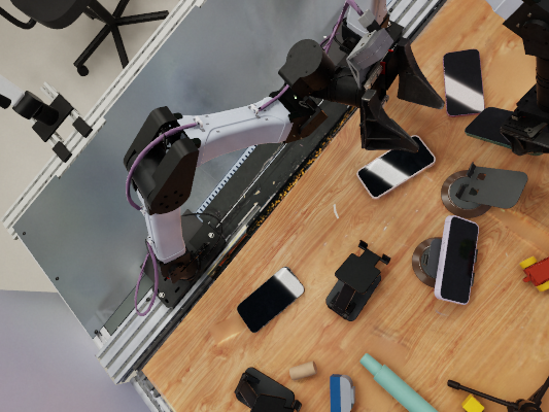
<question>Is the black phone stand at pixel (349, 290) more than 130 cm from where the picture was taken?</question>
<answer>no</answer>
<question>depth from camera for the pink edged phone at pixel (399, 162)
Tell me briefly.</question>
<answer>The depth is 82.2 cm.</answer>
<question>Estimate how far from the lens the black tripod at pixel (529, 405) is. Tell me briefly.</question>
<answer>Approximately 61.0 cm.</answer>
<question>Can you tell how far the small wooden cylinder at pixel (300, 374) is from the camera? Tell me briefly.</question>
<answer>That's 77.7 cm.</answer>
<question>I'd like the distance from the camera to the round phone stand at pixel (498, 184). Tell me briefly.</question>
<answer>Roughly 67.1 cm from the viewpoint.</answer>
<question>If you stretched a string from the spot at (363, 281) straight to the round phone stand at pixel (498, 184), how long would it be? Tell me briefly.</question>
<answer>It's about 27.9 cm.</answer>
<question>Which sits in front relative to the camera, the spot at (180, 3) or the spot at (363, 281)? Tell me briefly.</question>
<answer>The nearer one is the spot at (363, 281).</answer>
